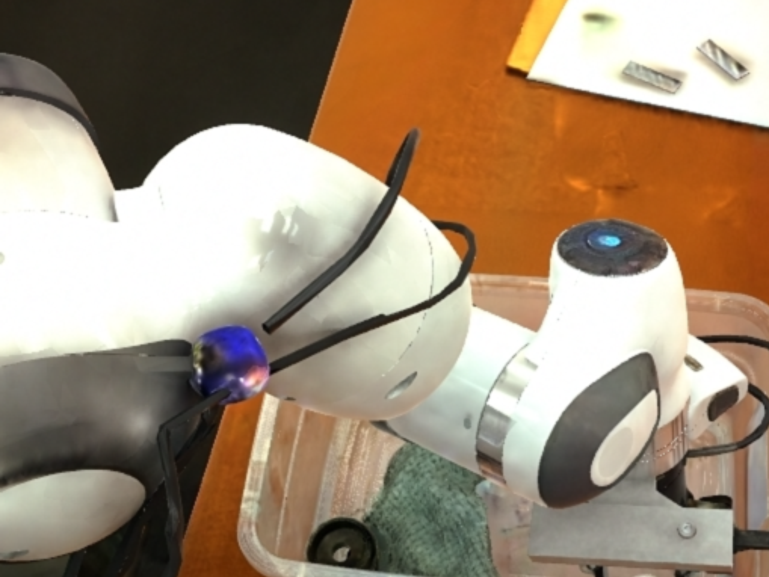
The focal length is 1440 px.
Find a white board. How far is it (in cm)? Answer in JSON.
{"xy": [617, 26], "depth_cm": 155.3}
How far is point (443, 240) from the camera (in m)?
0.677
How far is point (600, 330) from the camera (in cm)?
86.1
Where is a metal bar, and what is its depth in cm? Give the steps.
Location: (635, 67)
Edge pixels: (625, 66), (678, 88)
Apparent size = √((678 − 625)² + (88 − 66)²) = 57 px
Real size ≈ 6.1 cm
Distance = focal length × real size ÷ apparent size = 1440 × 6.1 ÷ 57 = 154.1 cm
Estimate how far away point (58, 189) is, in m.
0.561
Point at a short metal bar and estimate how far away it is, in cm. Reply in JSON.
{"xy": [713, 53], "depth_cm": 152.4}
